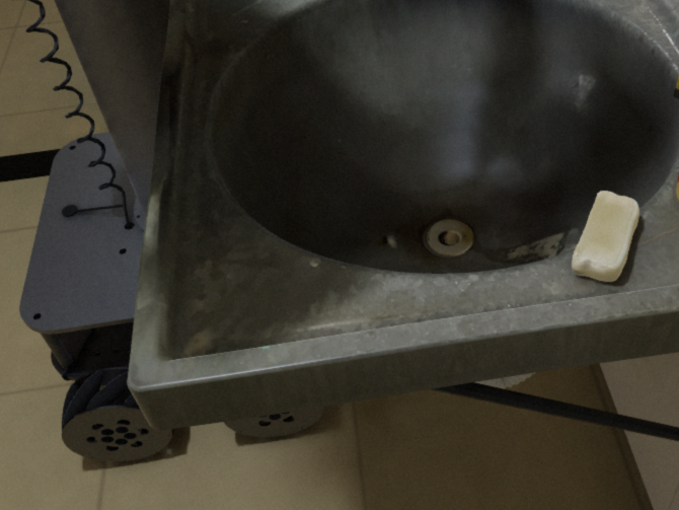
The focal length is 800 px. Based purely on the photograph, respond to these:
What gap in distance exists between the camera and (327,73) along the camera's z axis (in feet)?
3.212

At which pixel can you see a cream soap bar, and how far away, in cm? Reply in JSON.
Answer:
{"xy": [614, 218], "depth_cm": 62.6}

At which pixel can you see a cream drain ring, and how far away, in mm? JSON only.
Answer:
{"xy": [453, 233], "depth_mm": 952}

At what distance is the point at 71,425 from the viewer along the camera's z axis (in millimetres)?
1349

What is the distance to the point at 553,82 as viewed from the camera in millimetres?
949

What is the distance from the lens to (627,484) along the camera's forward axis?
1.320 meters

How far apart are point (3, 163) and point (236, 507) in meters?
1.157

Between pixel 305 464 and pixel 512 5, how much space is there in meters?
0.864

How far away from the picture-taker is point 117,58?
1.136 meters

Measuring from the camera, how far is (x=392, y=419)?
1.456 metres

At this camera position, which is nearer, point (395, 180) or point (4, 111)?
point (395, 180)

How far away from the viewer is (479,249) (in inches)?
36.33

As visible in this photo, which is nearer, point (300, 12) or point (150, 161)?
point (300, 12)

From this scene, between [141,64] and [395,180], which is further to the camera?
[141,64]

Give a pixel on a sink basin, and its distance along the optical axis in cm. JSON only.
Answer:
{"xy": [404, 57], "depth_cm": 100.6}

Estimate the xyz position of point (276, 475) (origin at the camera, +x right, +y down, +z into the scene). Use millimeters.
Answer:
(-108, 380, 1415)

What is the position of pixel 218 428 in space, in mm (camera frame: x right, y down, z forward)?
(-218, 314, 1490)

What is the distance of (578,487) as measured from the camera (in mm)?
1329

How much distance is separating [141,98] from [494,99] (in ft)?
1.732

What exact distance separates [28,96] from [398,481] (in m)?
1.534
